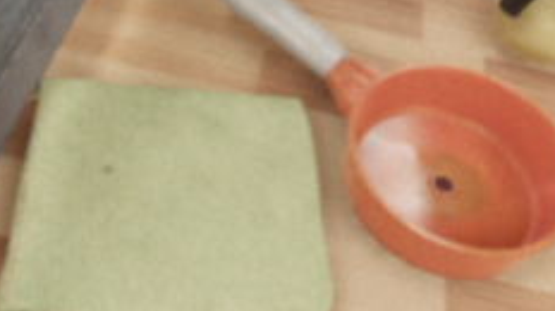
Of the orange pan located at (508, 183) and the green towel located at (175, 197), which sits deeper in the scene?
The orange pan
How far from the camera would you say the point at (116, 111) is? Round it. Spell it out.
Twenty-five centimetres
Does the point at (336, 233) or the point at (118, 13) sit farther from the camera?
The point at (118, 13)
